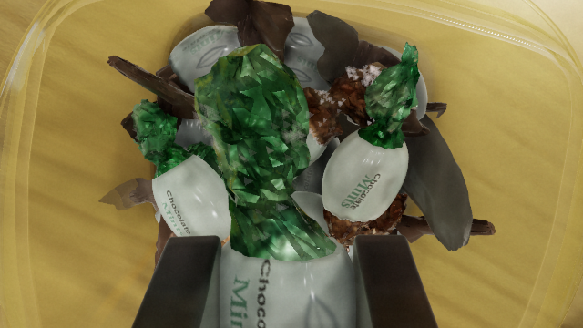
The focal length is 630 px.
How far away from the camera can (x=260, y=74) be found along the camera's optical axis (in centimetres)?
7.8

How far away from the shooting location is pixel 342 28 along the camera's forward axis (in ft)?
0.47

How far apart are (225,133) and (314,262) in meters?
0.02

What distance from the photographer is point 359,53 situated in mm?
165

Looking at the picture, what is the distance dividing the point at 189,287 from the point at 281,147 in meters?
0.02

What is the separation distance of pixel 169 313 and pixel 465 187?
106mm

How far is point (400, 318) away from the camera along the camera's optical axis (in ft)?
0.22

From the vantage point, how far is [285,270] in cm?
8.0

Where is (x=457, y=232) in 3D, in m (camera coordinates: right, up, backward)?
(0.040, -0.017, -0.151)

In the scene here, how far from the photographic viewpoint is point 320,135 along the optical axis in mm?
156

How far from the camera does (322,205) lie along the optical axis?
6.62 inches

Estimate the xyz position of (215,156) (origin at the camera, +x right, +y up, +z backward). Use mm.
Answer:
(-20, 2, -165)

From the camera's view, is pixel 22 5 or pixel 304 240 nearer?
pixel 304 240

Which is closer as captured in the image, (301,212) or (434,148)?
(301,212)

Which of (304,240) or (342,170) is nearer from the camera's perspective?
(304,240)

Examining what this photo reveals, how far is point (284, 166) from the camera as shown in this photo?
0.261 ft

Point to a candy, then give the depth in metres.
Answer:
(249, 122), 0.077 metres
